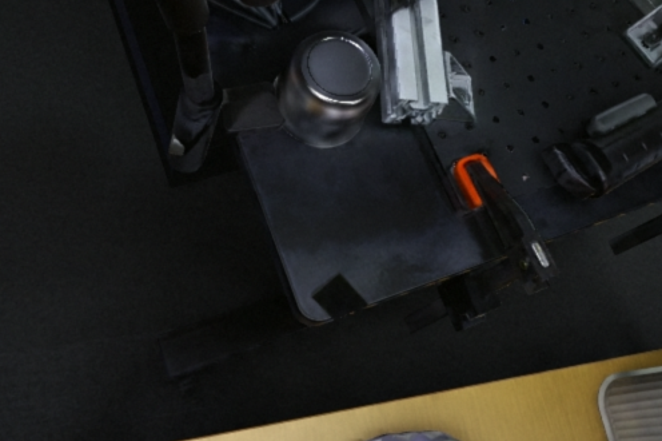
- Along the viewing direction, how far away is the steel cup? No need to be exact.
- Around 0.51 m.
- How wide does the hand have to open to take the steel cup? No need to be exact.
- Around 0.07 m.
